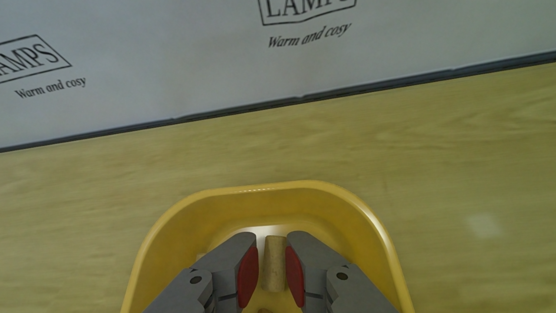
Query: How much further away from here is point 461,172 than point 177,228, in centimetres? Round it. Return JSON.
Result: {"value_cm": 4}
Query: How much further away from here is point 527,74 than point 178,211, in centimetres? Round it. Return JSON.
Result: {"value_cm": 9}
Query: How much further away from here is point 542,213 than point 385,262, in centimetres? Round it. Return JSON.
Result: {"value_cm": 5}
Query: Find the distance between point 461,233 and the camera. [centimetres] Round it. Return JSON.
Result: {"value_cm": 16}
